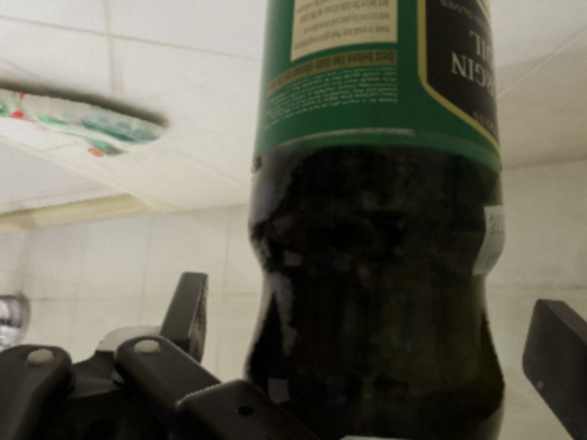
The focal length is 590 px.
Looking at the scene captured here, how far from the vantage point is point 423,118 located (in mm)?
133

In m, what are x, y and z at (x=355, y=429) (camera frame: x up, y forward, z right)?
(-0.041, 0.119, 0.012)

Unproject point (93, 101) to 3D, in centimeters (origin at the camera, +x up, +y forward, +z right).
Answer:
(7.7, 37.5, -13.1)

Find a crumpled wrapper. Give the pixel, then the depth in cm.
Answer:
[118, 140], 38.7 cm

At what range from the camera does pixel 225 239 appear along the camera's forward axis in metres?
0.58

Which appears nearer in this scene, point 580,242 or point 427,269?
point 427,269

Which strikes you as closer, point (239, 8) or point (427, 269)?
point (427, 269)

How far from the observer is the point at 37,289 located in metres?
0.72

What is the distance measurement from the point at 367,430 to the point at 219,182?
42.0 centimetres

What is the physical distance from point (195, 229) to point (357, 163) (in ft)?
1.62

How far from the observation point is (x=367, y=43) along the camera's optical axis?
0.451ft

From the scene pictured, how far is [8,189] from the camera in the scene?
2.439 ft

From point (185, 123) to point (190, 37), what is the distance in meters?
0.11

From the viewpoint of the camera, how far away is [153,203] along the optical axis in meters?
0.60

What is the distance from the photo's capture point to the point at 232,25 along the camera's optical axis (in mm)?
286

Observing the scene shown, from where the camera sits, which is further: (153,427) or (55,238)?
(55,238)

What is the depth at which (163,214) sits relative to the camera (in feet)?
2.09

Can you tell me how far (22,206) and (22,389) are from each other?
708 mm
